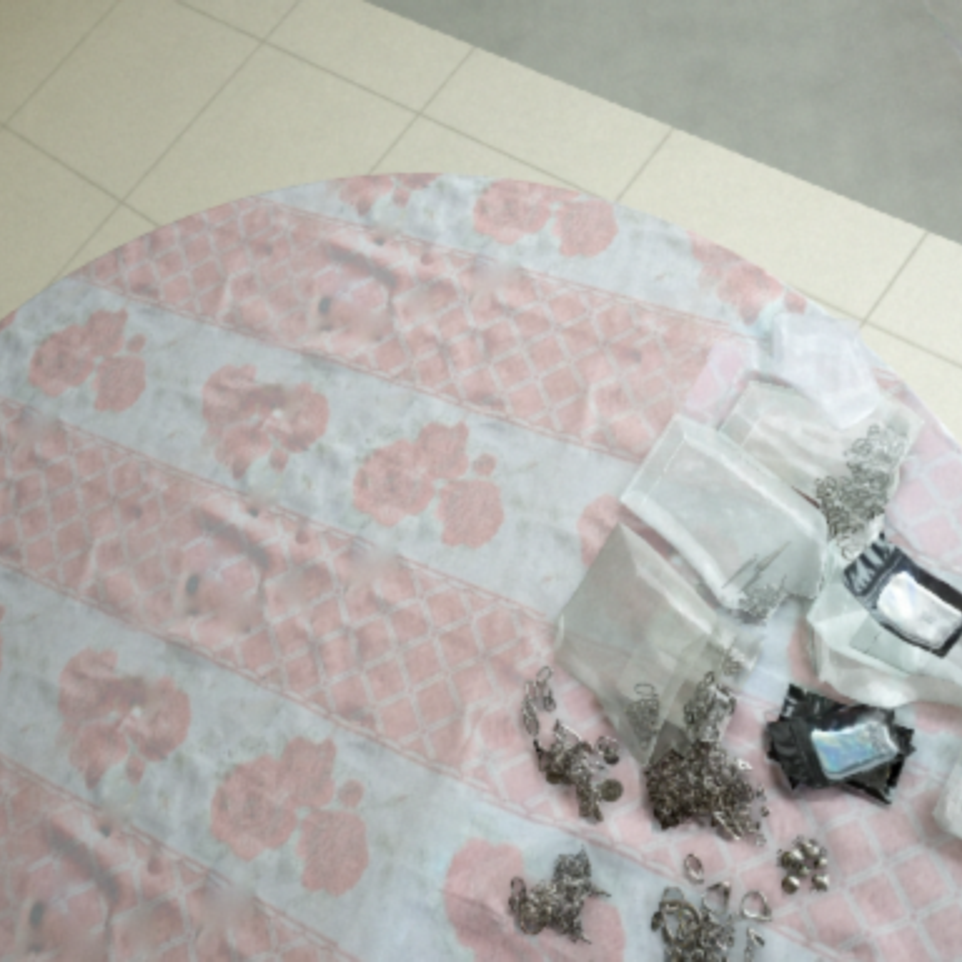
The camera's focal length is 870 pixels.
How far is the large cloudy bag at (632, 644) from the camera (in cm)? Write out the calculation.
Actual span: about 11.5 cm
Endpoints: (568, 603), (685, 678)
Span in the image = sqrt((685 - 568)^2 + (678 - 603)^2) = 139 px
Distance from the camera = focal length * actual span / span in the image = 870 * 11.5 / 139 = 72.0 cm
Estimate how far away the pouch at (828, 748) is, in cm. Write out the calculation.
Actual span: about 9.0 cm
Endpoints: (779, 758), (899, 735)
Span in the image = sqrt((899 - 779)^2 + (758 - 735)^2) = 122 px
Distance from the camera = focal length * actual span / span in the image = 870 * 9.0 / 122 = 64.2 cm
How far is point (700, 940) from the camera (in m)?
0.634
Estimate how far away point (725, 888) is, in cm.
64.7
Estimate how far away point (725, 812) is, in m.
0.662
